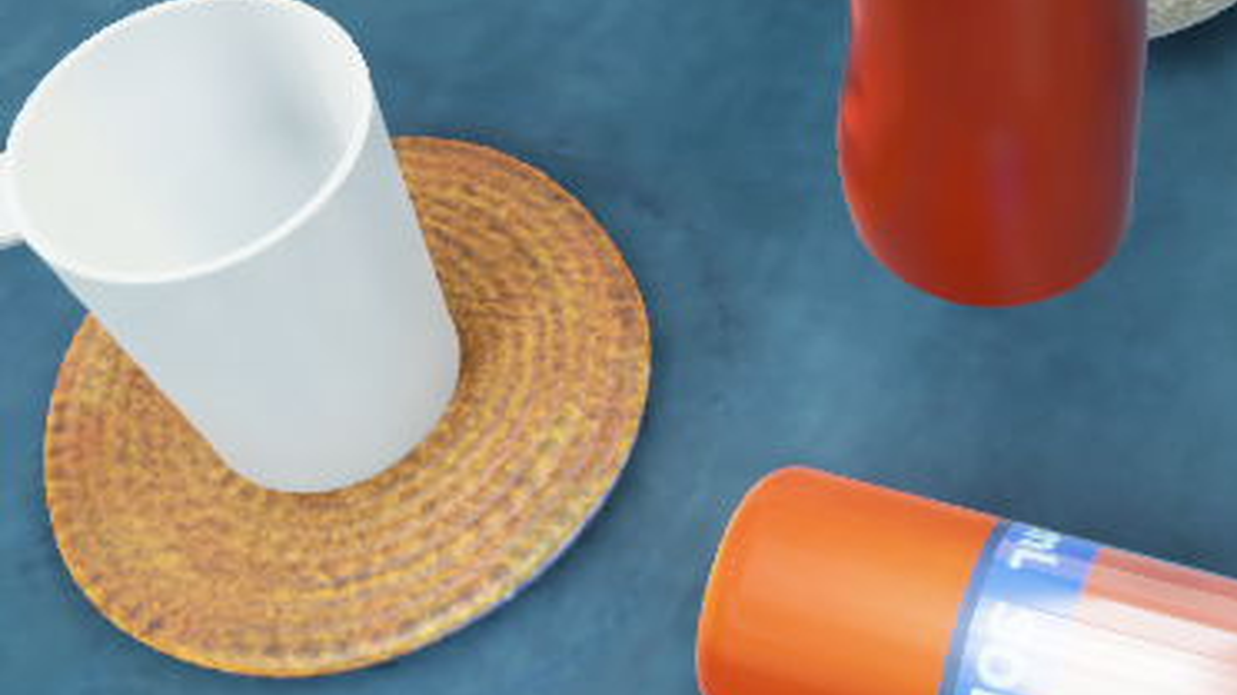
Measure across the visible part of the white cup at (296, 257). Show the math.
Physical span: about 12.1 cm
Endpoints: (76, 47), (448, 403)
Span in the image = sqrt((448 - 76)^2 + (403 - 47)^2) = 515 px
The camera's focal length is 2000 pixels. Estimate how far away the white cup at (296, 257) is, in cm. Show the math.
Distance from the camera = focal length * physical span / span in the image = 2000 * 12.1 / 515 = 47.0 cm
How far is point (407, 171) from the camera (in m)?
0.549
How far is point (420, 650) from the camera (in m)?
0.468
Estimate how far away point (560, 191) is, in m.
0.541
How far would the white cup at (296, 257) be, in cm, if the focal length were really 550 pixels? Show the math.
Distance from the camera = focal length * physical span / span in the image = 550 * 12.1 / 515 = 12.9 cm
